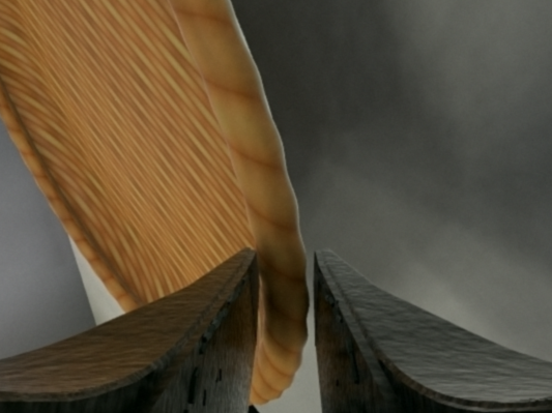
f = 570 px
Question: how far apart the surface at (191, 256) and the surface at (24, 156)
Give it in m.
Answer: I'd say 0.09 m.

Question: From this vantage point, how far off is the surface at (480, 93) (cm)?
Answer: It's 9 cm away.

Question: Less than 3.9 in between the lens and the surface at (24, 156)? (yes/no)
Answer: no

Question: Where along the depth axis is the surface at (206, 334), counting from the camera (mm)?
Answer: The surface at (206, 334) sits about 58 mm away.

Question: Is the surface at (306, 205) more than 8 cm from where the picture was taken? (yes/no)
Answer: yes

